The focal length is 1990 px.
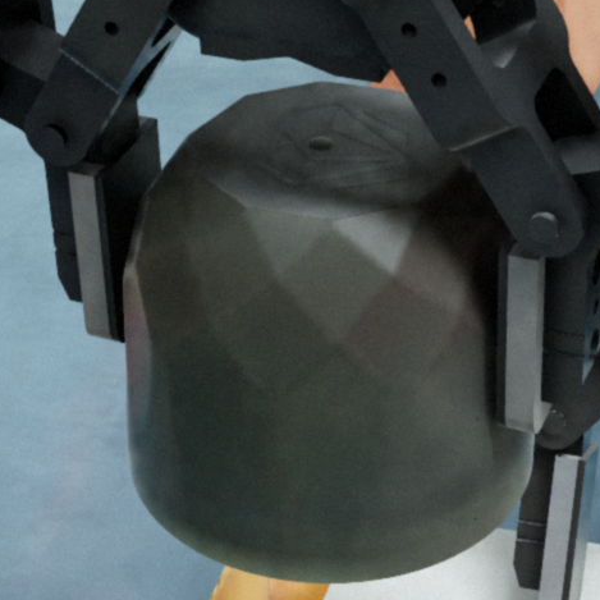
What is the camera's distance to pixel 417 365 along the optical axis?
1.061 ft

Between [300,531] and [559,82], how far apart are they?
0.286 feet

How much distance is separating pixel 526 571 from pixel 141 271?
14.5cm

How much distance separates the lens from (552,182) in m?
0.306

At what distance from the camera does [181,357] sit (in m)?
0.331

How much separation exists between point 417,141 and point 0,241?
0.362 m

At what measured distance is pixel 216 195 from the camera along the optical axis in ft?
1.072

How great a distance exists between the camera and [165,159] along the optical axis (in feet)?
2.371

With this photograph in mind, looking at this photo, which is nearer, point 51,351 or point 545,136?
point 545,136

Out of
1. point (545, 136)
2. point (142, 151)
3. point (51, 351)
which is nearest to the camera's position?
point (545, 136)

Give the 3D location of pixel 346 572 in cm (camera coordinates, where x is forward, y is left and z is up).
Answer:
(34.2, -0.8, -4.7)

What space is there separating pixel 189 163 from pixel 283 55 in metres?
0.031

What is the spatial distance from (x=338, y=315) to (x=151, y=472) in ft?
0.181

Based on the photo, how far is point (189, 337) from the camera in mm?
328

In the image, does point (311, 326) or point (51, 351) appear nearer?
point (311, 326)

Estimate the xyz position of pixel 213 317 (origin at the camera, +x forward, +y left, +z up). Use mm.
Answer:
(323, 14, -3)

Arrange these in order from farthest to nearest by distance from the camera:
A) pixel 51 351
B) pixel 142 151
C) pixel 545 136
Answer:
pixel 51 351, pixel 142 151, pixel 545 136

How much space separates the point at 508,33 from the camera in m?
0.317

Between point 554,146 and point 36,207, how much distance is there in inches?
16.16

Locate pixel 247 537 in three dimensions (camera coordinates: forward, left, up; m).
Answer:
(0.342, 0.009, -0.041)

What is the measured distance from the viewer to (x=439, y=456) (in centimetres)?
33.5

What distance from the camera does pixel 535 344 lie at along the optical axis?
32.6 centimetres
